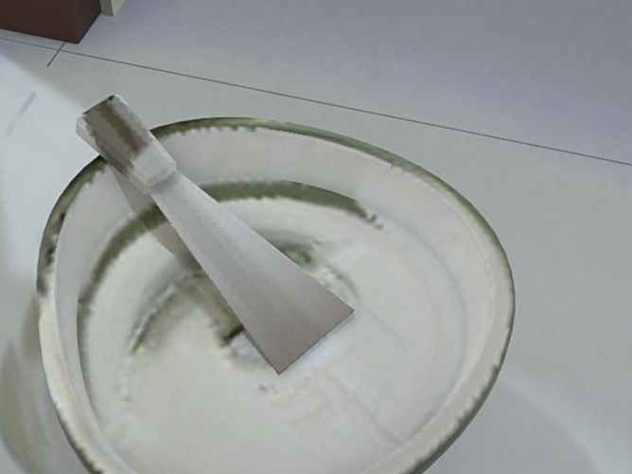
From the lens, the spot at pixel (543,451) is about 63.5cm away.
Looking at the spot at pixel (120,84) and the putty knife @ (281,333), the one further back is the spot at pixel (120,84).
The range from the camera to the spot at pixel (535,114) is 82.6cm.
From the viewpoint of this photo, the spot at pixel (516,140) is 80.6cm away.
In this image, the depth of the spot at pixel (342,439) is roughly 51.7cm.
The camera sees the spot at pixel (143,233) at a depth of 60.0cm.
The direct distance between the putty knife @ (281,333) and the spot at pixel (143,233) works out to 10.9cm.
